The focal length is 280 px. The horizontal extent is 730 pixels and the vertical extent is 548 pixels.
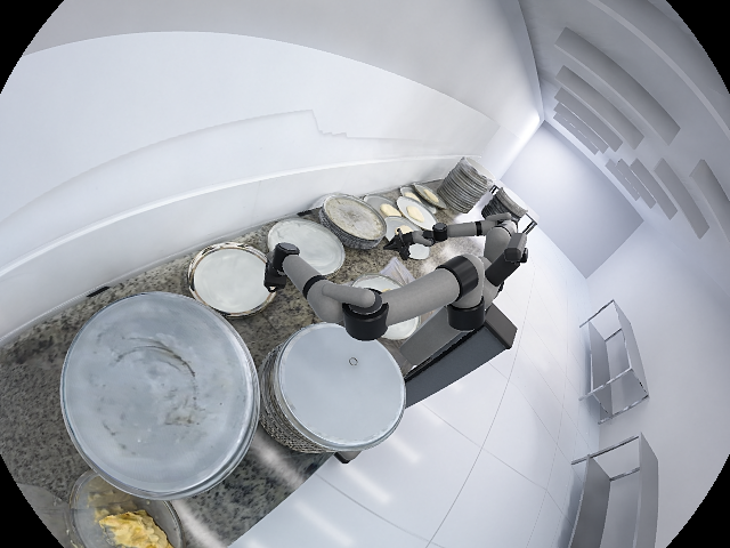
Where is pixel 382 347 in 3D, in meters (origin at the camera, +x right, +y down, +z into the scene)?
(0.050, 0.209, 0.779)

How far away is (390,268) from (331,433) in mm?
964

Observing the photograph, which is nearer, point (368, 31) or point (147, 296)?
point (147, 296)

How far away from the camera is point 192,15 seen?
1.245 ft

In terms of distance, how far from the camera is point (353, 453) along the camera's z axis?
1.268 meters

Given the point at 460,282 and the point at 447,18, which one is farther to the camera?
the point at 447,18

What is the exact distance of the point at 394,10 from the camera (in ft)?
2.508

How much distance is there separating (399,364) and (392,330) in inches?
6.15

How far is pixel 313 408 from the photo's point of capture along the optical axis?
57.3 centimetres

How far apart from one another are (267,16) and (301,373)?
0.981m

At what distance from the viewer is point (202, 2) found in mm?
368

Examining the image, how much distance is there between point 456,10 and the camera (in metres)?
0.931

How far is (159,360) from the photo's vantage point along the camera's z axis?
34.5 cm

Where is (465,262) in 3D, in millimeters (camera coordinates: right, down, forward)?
(218, -26, 578)

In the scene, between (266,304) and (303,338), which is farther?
(266,304)

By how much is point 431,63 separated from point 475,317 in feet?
4.572

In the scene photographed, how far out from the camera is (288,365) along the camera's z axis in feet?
2.044
